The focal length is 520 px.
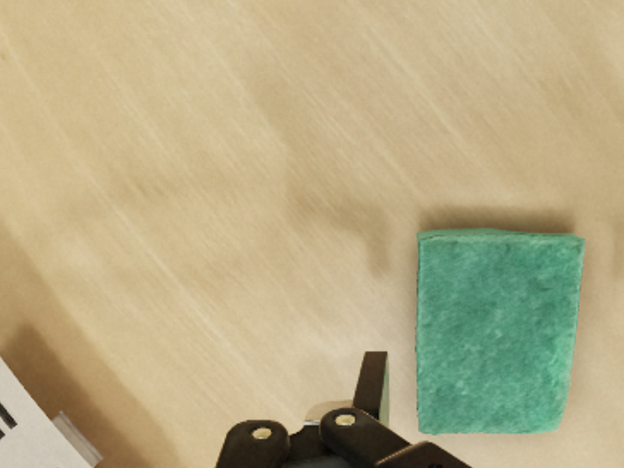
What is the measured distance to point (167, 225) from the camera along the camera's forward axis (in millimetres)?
217

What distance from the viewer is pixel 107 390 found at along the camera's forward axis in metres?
0.241

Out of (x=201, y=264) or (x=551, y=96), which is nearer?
(x=551, y=96)

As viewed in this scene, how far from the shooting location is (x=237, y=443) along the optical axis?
0.105 m

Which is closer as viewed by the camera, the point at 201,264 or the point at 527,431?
the point at 527,431

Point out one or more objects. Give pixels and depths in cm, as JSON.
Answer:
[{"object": "green sponge", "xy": [515, 294], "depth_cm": 17.8}]

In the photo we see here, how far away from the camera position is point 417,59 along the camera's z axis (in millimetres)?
184

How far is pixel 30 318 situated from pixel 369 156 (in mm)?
187

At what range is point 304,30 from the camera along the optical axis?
190 millimetres

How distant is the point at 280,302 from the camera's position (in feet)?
0.700

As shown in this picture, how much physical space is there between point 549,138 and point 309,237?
0.326 feet

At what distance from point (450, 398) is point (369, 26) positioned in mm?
145

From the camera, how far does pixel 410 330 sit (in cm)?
20.5

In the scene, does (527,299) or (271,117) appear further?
(271,117)

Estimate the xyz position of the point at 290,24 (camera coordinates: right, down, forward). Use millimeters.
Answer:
(-11, -80, 191)

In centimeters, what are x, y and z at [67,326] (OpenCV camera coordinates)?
(-12.2, 4.0, 23.8)

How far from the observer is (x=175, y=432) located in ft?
0.782

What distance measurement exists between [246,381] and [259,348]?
18 millimetres
